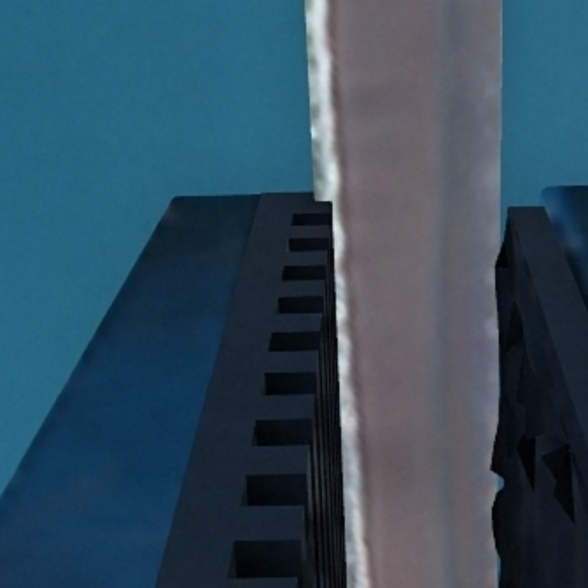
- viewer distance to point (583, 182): 10cm.
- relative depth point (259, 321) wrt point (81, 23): -4cm.
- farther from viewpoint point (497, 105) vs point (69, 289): Point (69, 289).
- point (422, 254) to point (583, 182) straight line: 3cm.
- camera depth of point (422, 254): 7cm.
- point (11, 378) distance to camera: 11cm.
